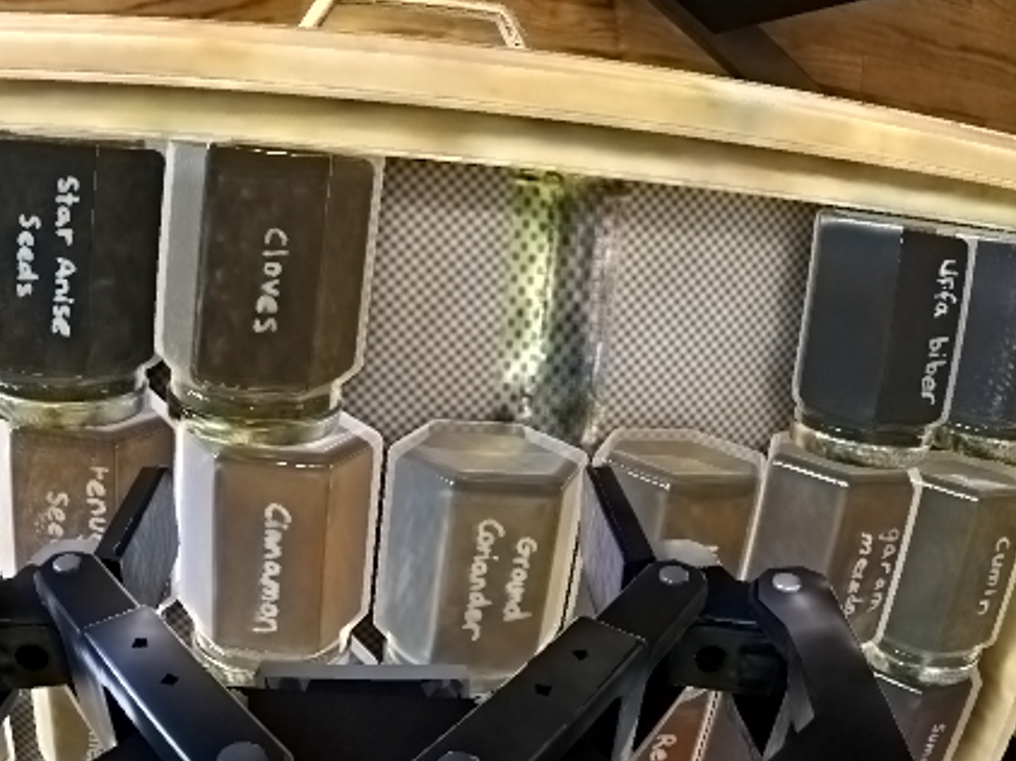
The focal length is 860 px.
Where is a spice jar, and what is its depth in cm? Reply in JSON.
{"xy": [266, 275], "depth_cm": 27.0}
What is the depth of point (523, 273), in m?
0.349
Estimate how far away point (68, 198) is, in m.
0.262
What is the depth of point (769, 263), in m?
0.357
